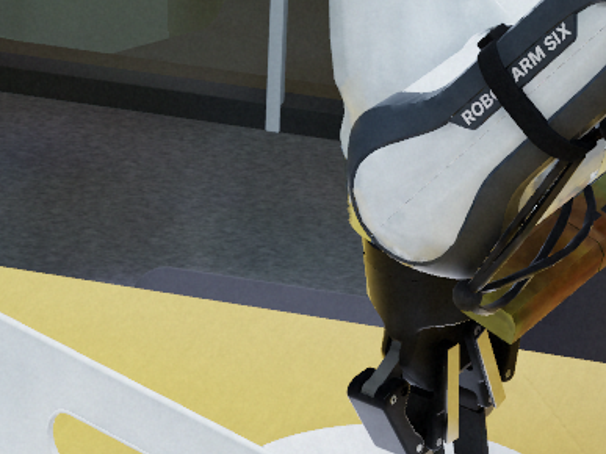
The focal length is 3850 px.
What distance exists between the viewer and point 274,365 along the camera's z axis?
7.773ft

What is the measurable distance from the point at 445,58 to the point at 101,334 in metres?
0.468

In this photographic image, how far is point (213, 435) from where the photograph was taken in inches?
76.48

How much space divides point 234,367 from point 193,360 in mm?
26

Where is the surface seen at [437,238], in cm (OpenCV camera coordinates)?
(6.7, 0.6, 191.4)

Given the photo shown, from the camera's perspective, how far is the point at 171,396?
2.325m

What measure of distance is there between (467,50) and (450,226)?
0.104m

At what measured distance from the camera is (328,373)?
2363mm

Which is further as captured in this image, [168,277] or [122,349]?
[168,277]

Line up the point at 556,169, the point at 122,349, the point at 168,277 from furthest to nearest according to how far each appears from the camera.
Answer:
the point at 168,277 > the point at 122,349 > the point at 556,169

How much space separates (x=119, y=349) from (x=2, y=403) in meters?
0.323

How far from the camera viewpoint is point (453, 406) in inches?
84.30

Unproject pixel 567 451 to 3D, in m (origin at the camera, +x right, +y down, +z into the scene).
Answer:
(0.157, 0.133, 2.282)

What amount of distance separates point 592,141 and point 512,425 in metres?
0.473

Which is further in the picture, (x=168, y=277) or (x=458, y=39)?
(x=168, y=277)

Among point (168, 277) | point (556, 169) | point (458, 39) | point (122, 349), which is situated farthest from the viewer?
point (168, 277)

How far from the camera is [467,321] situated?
2143mm

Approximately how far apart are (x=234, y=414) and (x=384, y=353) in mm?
212

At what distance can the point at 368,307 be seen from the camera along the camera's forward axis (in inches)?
121.41

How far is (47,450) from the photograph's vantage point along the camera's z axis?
6.697 ft

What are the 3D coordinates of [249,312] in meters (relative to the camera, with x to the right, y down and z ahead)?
(-0.034, 0.054, 2.437)

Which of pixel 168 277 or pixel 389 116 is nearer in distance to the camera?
pixel 389 116

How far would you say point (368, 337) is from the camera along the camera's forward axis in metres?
2.411
